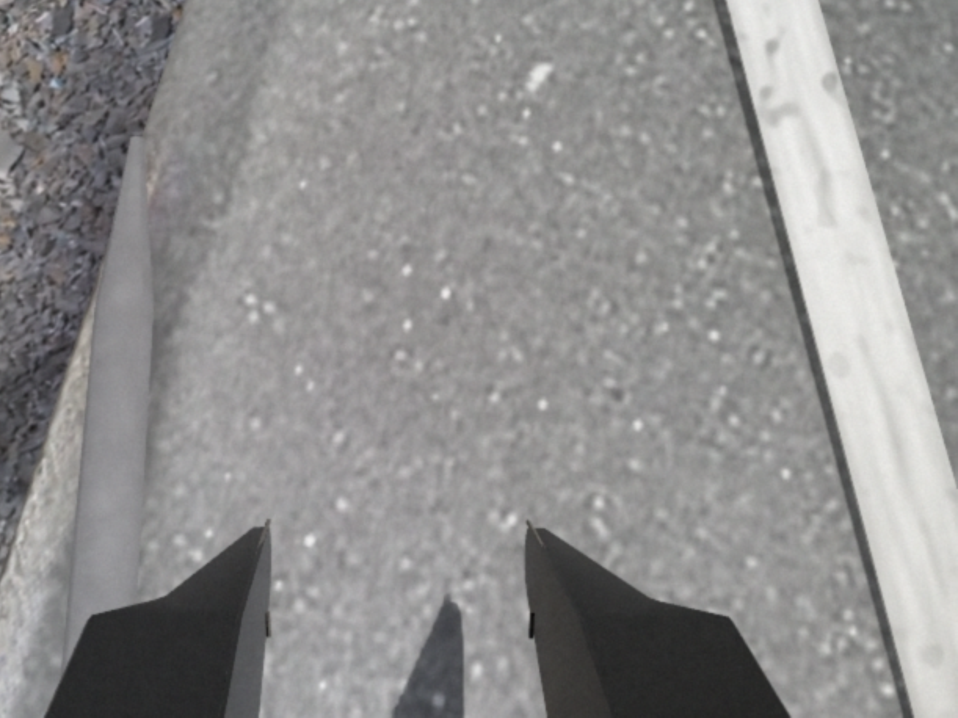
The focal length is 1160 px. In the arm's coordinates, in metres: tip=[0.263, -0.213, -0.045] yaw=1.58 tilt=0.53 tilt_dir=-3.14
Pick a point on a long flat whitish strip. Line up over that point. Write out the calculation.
Long flat whitish strip: at (817, 108)
Going straight down, the gripper lands at: (386, 553)
Error right in the picture ~ 0.062 m
Error up in the picture ~ 0.063 m
Picture right, in the arm's axes = (cos(yaw), sin(yaw)) = (cos(1.58), sin(1.58)) = (-0.009, 1.000)
Picture up, in the arm's axes = (-sin(yaw), cos(yaw)) = (-1.000, -0.009)
Move = error right * picture right + error up * picture up = 0.062 * (-0.009, 1.000) + 0.063 * (-1.000, -0.009) = (-0.064, 0.061) m
Goal = tip + move = (0.263, -0.213) + (-0.064, 0.061) = (0.199, -0.152) m
Length of the move = sqrt((-0.064)**2 + 0.061**2) = 0.088 m
Lined up already (within 0.02 m)? 0.088 >= 0.02, so no
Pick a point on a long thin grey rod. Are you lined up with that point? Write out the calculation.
Long thin grey rod: at (119, 298)
Going straight down, the gripper lands at: (386, 553)
Error right in the picture ~ -0.036 m
Error up in the picture ~ 0.032 m
Picture right, in the arm's axes = (cos(yaw), sin(yaw)) = (cos(1.58), sin(1.58)) = (-0.009, 1.000)
Picture up, in the arm's axes = (-sin(yaw), cos(yaw)) = (-1.000, -0.009)
Move = error right * picture right + error up * picture up = -0.036 * (-0.009, 1.000) + 0.032 * (-1.000, -0.009) = (-0.032, -0.036) m
Goal = tip + move = (0.263, -0.213) + (-0.032, -0.036) = (0.231, -0.249) m
Length of the move = sqrt((-0.032)**2 + (-0.036)**2) = 0.048 m
Lined up (within 0.02 m)? 0.048 >= 0.02, so no
